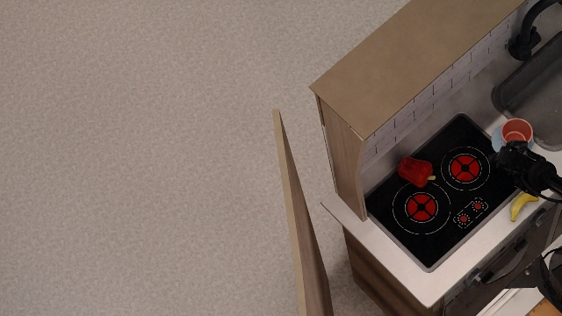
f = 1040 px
Prompt: Tell me how far it is between the red bell pepper at (412, 169) and the yellow banana at (515, 206). [feet]
Response: 0.7 ft

Prompt: Judging by depth only, is the spot at (399, 311) nearer to the viewer than the red bell pepper at (412, 169)?
Response: nope

Prompt: The yellow banana at (515, 206) nearer to the lens than the spot at (152, 110)?
Response: yep

Prompt: How far apart are the spot at (266, 110) and the spot at (399, 311) in real space, point to point (feet)?
Response: 2.3 ft

Prompt: Roughly how far is the spot at (195, 256) from the spot at (243, 305) in the actual scene (feet)?
Response: 0.6 ft

Prompt: How far are the spot at (41, 19) and the spot at (152, 110) from each other (feet)?
Response: 1.5 ft

Prompt: How much further from the lens than the spot at (243, 305) is the spot at (41, 19) (feet)?
Response: 1.4 ft

Prompt: I want to know how far the spot at (31, 72) is from the camera. [feet]
Response: 9.3 ft

